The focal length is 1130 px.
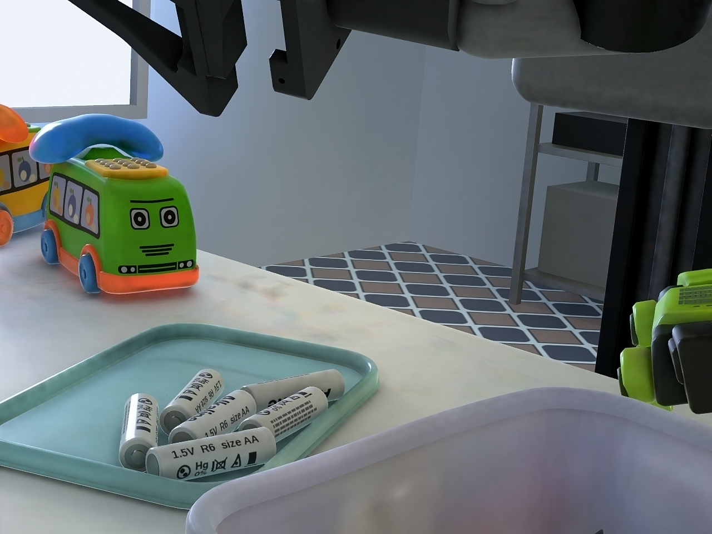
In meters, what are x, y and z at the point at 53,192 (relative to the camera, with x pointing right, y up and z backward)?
(-0.191, 0.047, -0.713)

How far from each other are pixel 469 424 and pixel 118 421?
0.580ft

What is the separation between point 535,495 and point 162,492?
13.1 centimetres

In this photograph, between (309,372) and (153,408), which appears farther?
(309,372)

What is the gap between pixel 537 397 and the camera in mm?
377

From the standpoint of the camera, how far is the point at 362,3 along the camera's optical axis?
1.282 feet

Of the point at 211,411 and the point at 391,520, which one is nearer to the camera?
the point at 391,520

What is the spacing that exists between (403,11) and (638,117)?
398 millimetres

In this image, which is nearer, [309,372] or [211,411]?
[211,411]

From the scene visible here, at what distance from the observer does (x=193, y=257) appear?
666 millimetres

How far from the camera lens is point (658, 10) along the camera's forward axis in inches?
15.21

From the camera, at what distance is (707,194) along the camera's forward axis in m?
0.83

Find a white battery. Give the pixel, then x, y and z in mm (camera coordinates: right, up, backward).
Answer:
[262,448], at (-36, -69, -431)

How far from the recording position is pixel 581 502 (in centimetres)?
38.8

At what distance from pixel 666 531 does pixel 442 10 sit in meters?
0.19

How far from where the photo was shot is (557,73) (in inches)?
30.14

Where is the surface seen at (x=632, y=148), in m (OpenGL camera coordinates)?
(0.211, 0.091, -0.862)

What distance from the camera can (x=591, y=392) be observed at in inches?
15.05
